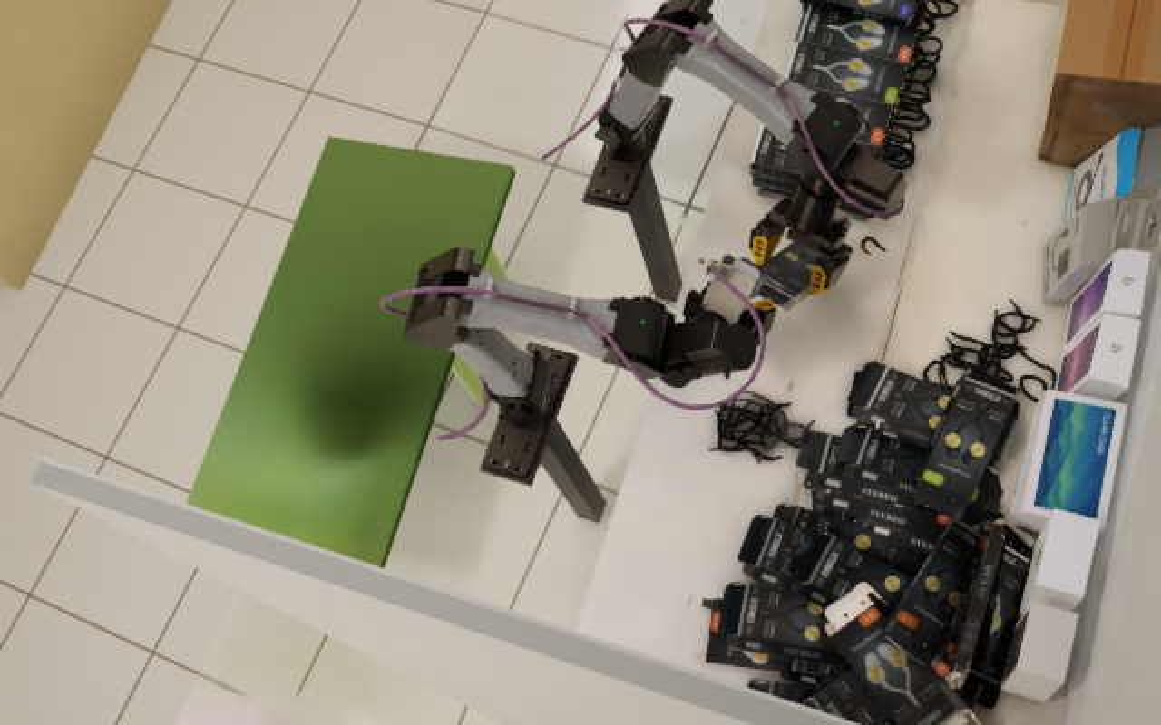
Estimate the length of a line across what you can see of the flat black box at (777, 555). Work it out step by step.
Physical size ≈ 8.7 cm
Endpoints: (767, 585), (789, 523)
Size in pixels = √((789 − 767)² + (585 − 523)²) = 66 px
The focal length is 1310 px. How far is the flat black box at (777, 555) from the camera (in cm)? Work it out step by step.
Depth = focal length × physical size / size in pixels = 1310 × 8.7 / 66 = 172.7 cm
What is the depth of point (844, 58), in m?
1.952
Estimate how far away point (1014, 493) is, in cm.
170.5
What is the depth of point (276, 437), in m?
2.183
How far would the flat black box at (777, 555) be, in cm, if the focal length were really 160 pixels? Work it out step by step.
Depth = focal length × physical size / size in pixels = 160 × 8.7 / 66 = 21.1 cm
